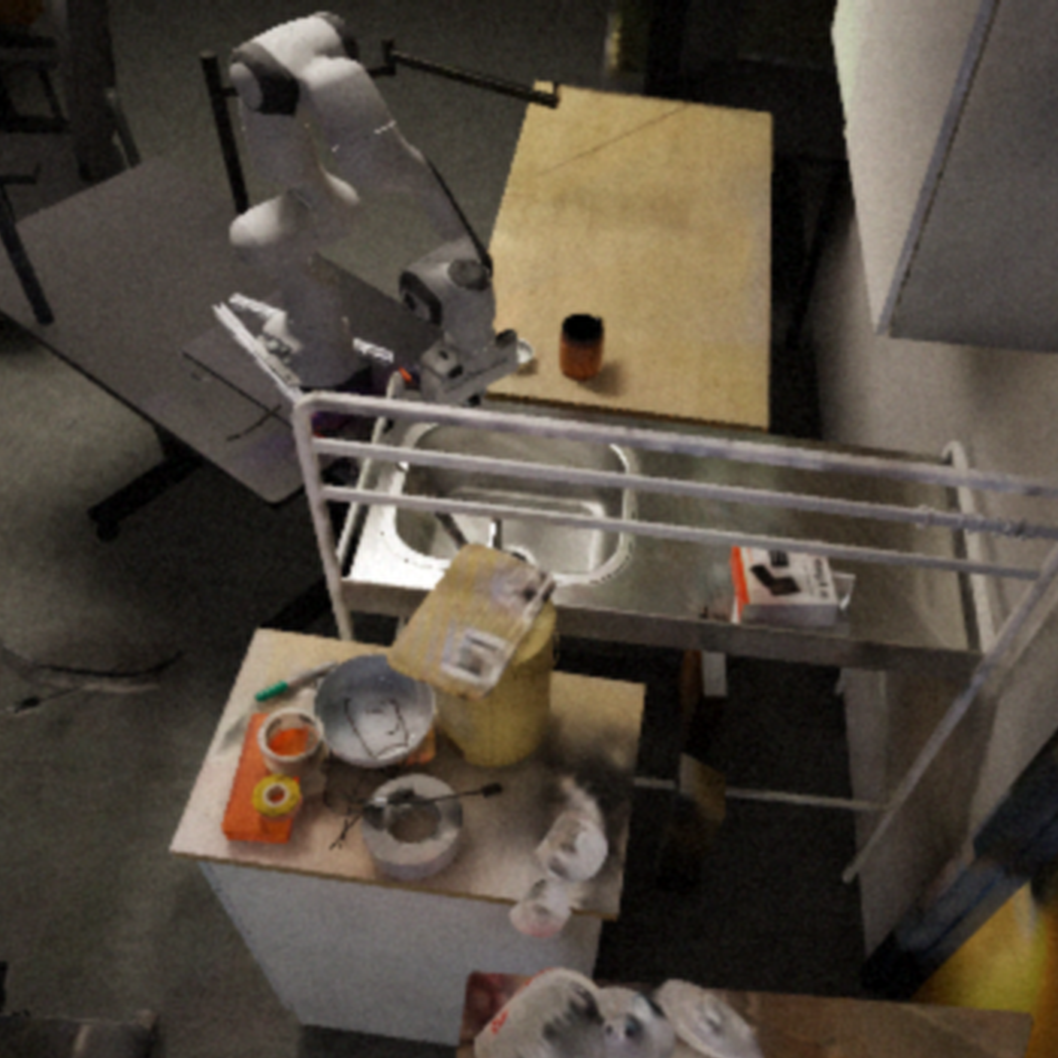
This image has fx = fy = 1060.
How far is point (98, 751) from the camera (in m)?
2.599
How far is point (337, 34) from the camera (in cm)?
168.4
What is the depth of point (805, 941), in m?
2.483
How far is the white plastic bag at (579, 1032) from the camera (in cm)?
140.9
